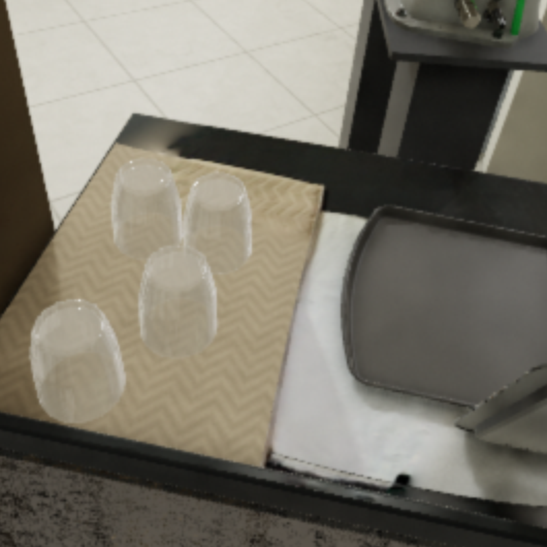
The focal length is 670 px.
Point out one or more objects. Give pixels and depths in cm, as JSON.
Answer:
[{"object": "dark grey tray", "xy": [486, 316], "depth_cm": 72.7}, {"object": "white cloth", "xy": [407, 438], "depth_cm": 63.2}, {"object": "translucent cup", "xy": [81, 343], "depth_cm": 56.9}]

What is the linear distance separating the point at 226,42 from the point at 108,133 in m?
0.69

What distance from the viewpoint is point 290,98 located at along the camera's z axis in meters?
2.30

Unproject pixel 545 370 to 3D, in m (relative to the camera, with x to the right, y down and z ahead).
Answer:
(0.170, 0.059, 0.412)

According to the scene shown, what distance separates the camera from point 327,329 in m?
0.71

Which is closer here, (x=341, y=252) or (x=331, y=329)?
(x=331, y=329)

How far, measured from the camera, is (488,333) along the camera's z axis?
0.71 metres

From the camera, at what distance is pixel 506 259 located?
0.79 metres

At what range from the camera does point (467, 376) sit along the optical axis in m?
0.68

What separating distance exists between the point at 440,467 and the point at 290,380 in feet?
0.52

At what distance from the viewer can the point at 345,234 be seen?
799 millimetres

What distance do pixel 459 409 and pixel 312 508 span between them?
0.18m

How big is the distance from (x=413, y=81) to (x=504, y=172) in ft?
4.04

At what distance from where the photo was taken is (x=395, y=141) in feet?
3.39

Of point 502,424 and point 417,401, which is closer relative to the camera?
point 502,424

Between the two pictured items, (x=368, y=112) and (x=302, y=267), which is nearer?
(x=302, y=267)

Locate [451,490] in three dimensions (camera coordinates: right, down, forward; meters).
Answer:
(0.158, 0.187, 0.603)

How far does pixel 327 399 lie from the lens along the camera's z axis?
65.4 cm
